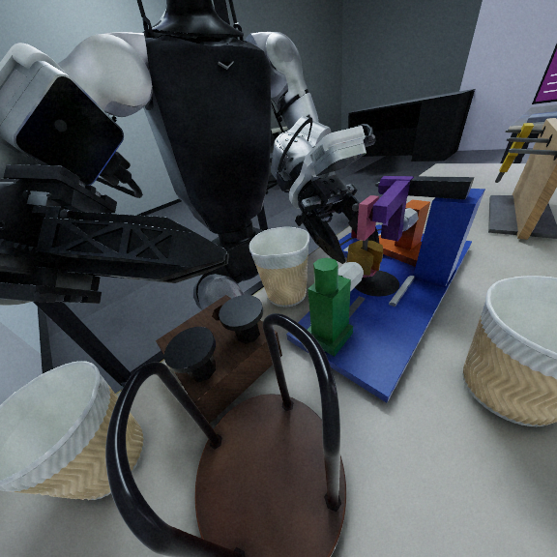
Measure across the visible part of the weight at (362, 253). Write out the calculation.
Actual size ≈ 3.6 cm
Edges: (348, 253), (382, 253)
Apparent size = 382 − 348 = 34 px
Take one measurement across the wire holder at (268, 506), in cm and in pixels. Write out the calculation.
Actual size ≈ 8.3 cm
Edges: (107, 435), (340, 435)
Apparent size = 340 − 107 = 233 px
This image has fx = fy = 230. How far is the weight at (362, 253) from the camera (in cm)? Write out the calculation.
Depth = focal length × actual size ÷ apparent size = 230 × 3.6 ÷ 34 = 24.4 cm
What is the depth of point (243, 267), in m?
0.55
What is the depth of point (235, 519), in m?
0.14
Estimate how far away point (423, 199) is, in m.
0.48
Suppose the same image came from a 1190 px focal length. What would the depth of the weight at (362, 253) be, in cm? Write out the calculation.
Depth = focal length × actual size ÷ apparent size = 1190 × 3.6 ÷ 34 = 126.0 cm
